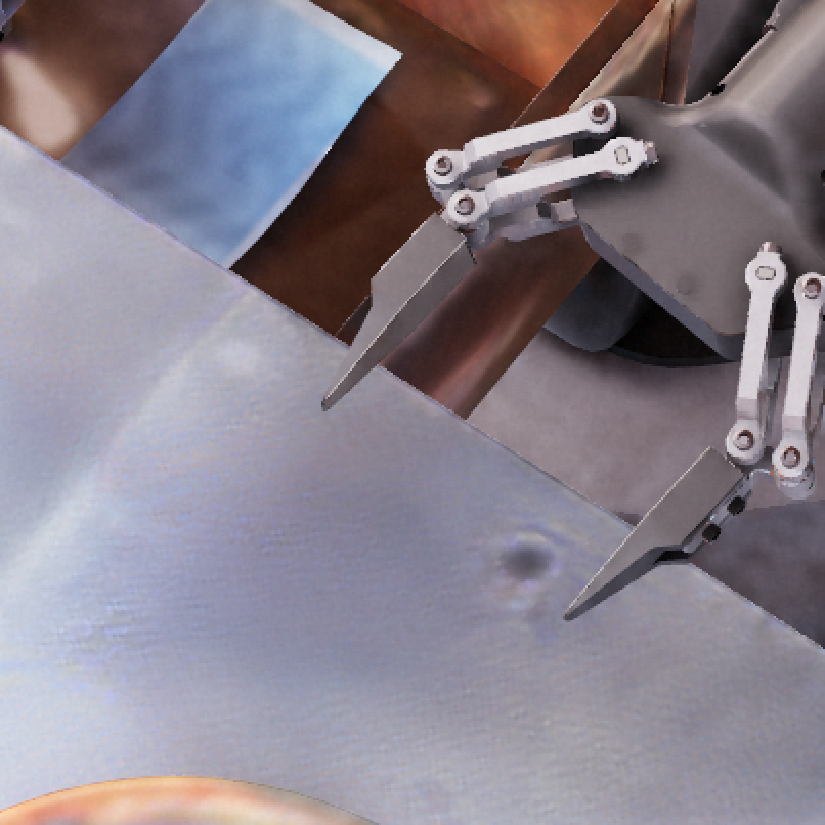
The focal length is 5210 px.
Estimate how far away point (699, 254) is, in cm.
140.2
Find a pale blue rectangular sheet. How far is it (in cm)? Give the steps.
Position in the image: (209, 185)
Endpoints: (160, 55), (314, 171)
Apparent size = √((314 - 160)² + (171 - 55)²) = 193 px
Physical size ≈ 7.1 cm
Depth = focal length · physical size / apparent size = 5210 · 7.1 / 193 = 191.7 cm
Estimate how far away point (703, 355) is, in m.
2.048
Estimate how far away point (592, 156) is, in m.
1.411
